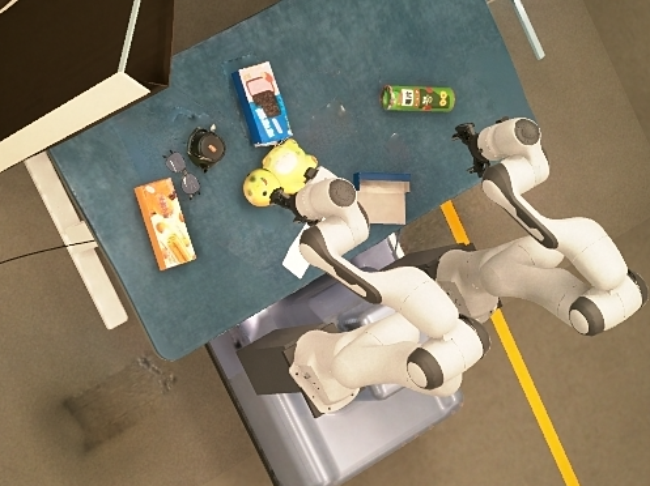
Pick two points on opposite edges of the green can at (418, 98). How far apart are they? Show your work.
Real span ≈ 21.2 cm
Endpoints: (380, 97), (454, 100)
Span in pixels = √((454 - 380)² + (100 - 97)²) = 74 px
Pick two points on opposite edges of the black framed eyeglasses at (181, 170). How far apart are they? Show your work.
Real span ≈ 12.3 cm
Endpoints: (170, 154), (196, 193)
Span in pixels = √((196 - 170)² + (193 - 154)²) = 47 px
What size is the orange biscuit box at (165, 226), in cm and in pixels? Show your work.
Real span ≈ 22.2 cm
Endpoints: (152, 183), (178, 264)
Span in pixels = √((178 - 152)² + (264 - 183)²) = 85 px
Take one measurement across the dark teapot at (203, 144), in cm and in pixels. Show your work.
Real span ≈ 11.2 cm
Endpoints: (194, 129), (215, 164)
Span in pixels = √((215 - 194)² + (164 - 129)²) = 41 px
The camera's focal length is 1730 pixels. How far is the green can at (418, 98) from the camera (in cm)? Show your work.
Depth = focal length · real span / span in pixels = 1730 · 21.2 / 74 = 495.6 cm
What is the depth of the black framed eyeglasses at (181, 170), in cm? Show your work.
Depth = focal length · real span / span in pixels = 1730 · 12.3 / 47 = 452.7 cm
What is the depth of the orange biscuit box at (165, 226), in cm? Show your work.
Depth = focal length · real span / span in pixels = 1730 · 22.2 / 85 = 451.8 cm
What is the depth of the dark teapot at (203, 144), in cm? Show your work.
Depth = focal length · real span / span in pixels = 1730 · 11.2 / 41 = 472.6 cm
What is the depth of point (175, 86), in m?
4.58
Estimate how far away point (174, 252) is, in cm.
447.9
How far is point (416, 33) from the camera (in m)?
4.90
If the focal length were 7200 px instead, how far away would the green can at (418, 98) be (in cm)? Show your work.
Depth = focal length · real span / span in pixels = 7200 · 21.2 / 74 = 2062.7 cm
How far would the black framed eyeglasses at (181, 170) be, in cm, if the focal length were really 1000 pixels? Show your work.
Depth = focal length · real span / span in pixels = 1000 · 12.3 / 47 = 261.7 cm
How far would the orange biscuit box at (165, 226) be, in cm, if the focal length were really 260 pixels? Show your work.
Depth = focal length · real span / span in pixels = 260 · 22.2 / 85 = 67.9 cm
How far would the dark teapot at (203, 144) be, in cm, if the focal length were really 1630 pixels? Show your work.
Depth = focal length · real span / span in pixels = 1630 · 11.2 / 41 = 445.3 cm
